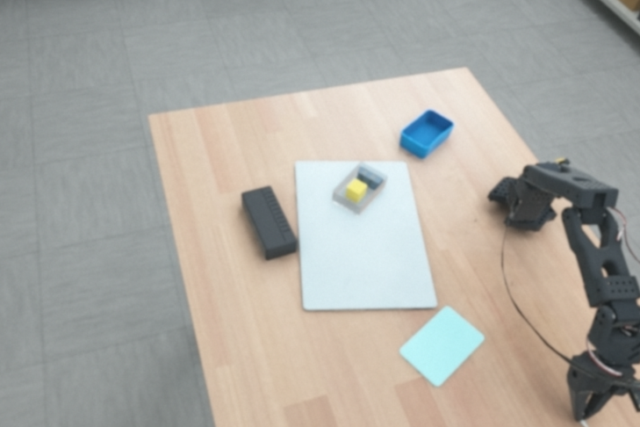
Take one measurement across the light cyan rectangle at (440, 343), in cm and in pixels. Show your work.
Physical size ≈ 7.0 cm
Opposite edges: (423, 326), (460, 363)
Size in the image = sqrt((460 - 423)^2 + (363 - 326)^2) = 52 px
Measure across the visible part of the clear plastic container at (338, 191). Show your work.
Physical size ≈ 6.2 cm
Opposite edges: (345, 176), (373, 201)
Size in the image = sqrt((373 - 345)^2 + (201 - 176)^2) = 38 px
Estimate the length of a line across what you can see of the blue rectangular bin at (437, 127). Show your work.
Physical size ≈ 6.7 cm
Opposite edges: (414, 119), (438, 146)
Size in the image = sqrt((438 - 414)^2 + (146 - 119)^2) = 36 px
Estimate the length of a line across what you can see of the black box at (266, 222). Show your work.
Physical size ≈ 5.7 cm
Opposite edges: (252, 229), (285, 215)
Size in the image = sqrt((285 - 252)^2 + (229 - 215)^2) = 36 px
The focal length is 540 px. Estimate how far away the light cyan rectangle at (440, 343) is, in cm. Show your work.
Depth = focal length * physical size / size in the image = 540 * 7.0 / 52 = 72.7 cm
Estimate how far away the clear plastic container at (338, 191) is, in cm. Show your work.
Depth = focal length * physical size / size in the image = 540 * 6.2 / 38 = 88.1 cm
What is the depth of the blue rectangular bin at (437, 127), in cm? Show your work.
Depth = focal length * physical size / size in the image = 540 * 6.7 / 36 = 100.5 cm
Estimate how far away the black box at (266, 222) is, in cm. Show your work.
Depth = focal length * physical size / size in the image = 540 * 5.7 / 36 = 85.5 cm
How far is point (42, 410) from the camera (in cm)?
140.1
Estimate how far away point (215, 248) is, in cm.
82.7
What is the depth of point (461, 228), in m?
0.884
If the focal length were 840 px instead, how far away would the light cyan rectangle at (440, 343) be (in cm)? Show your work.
Depth = focal length * physical size / size in the image = 840 * 7.0 / 52 = 113.1 cm
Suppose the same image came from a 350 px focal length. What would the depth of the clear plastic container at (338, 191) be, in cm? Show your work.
Depth = focal length * physical size / size in the image = 350 * 6.2 / 38 = 57.1 cm
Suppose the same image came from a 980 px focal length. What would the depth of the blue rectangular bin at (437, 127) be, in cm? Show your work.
Depth = focal length * physical size / size in the image = 980 * 6.7 / 36 = 182.4 cm
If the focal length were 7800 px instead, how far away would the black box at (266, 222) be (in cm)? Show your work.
Depth = focal length * physical size / size in the image = 7800 * 5.7 / 36 = 1235.0 cm
